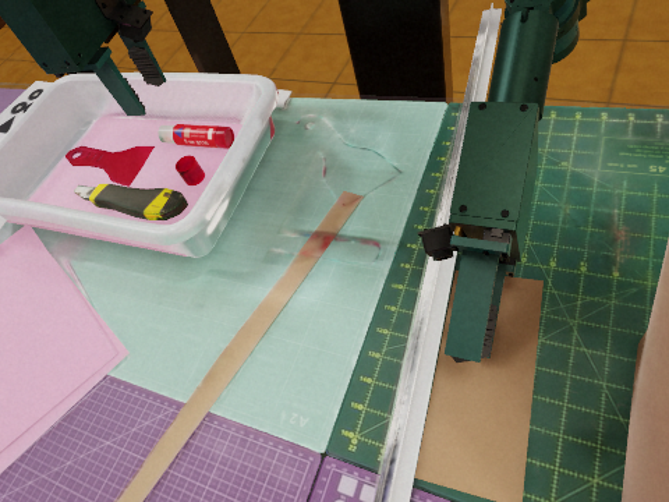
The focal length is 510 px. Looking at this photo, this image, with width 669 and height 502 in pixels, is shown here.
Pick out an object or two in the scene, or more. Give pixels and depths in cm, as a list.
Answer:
- white plastic tray (38, 141): 75.5 cm
- mint green cutting mat (156, 290): 58.4 cm
- purple cutting mat (102, 423): 49.9 cm
- long metal ruler (428, 339): 47.6 cm

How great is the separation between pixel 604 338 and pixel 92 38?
52.0 cm

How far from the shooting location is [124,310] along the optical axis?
0.578 meters

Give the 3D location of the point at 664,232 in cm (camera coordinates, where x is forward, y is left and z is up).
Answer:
(49.2, -29.9, 1.7)

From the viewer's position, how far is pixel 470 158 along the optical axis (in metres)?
0.359

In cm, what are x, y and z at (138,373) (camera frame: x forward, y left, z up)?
(52.4, 20.6, -12.9)

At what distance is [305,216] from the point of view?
0.600 m

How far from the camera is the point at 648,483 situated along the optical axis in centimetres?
25.4

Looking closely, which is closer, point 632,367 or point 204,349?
point 632,367

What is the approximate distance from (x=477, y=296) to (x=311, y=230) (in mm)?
257

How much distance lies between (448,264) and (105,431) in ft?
1.245

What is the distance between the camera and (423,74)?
799mm

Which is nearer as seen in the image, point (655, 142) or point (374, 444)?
point (374, 444)

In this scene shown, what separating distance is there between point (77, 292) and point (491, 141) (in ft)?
1.669

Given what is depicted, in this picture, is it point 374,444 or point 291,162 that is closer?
point 374,444

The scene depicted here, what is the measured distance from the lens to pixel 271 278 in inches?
21.99

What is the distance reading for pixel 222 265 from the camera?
58.5cm

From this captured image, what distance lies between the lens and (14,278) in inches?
25.49
